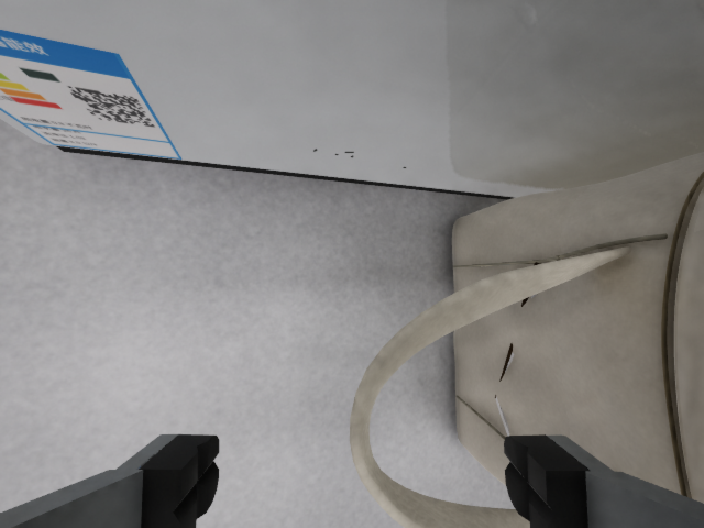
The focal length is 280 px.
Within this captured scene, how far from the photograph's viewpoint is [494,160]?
0.203m

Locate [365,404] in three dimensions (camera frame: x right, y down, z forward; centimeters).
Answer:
(0.4, 4.3, 8.7)

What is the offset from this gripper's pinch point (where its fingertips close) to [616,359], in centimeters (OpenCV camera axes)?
(10.8, -1.5, 4.0)

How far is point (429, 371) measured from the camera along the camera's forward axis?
0.920 feet

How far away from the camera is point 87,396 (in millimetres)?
193

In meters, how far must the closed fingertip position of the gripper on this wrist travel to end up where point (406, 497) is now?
0.046

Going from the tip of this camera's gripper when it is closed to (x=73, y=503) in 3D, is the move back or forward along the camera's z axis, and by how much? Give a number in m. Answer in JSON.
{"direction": "back", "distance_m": 0.028}

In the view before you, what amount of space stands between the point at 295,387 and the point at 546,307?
192 mm

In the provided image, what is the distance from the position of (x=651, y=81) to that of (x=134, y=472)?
22.3cm

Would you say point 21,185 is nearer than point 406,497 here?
No

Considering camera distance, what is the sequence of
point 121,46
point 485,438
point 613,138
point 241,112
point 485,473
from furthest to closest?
point 485,473 → point 485,438 → point 613,138 → point 241,112 → point 121,46

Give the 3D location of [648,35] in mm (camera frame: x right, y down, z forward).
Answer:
(103, -79, 99)

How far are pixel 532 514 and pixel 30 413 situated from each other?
0.278 m

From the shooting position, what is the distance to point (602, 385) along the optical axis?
126 mm

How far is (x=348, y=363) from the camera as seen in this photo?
0.833 ft

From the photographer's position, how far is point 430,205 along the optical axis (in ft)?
0.953

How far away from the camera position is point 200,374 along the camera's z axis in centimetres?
21.6

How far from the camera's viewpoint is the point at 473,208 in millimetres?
308

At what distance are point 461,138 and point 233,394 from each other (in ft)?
0.798

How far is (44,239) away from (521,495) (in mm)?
284

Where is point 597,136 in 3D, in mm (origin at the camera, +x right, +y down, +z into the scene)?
(147, -76, 171)

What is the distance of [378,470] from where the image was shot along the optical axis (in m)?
0.104

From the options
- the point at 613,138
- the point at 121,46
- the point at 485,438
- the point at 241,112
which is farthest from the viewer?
the point at 485,438

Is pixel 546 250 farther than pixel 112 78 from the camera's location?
Yes

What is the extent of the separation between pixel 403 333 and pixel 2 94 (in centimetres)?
20.1

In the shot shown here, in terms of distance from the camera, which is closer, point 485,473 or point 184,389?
point 184,389

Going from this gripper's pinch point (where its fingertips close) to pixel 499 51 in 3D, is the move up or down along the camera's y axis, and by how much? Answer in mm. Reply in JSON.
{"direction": "up", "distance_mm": 133}
